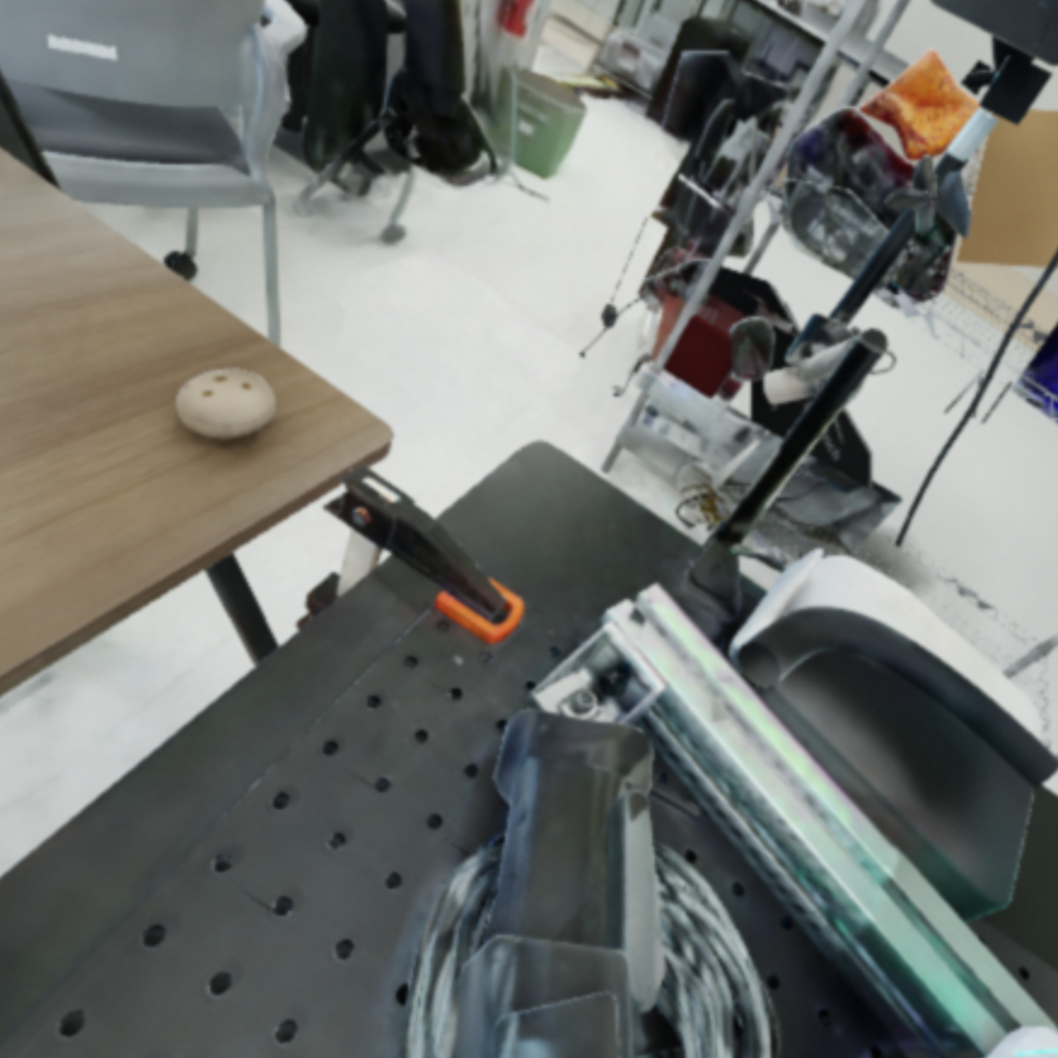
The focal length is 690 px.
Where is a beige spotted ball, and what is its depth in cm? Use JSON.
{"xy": [233, 404], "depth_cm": 42.6}
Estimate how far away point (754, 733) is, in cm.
32.7
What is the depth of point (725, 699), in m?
0.33
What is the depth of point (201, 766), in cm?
26.0
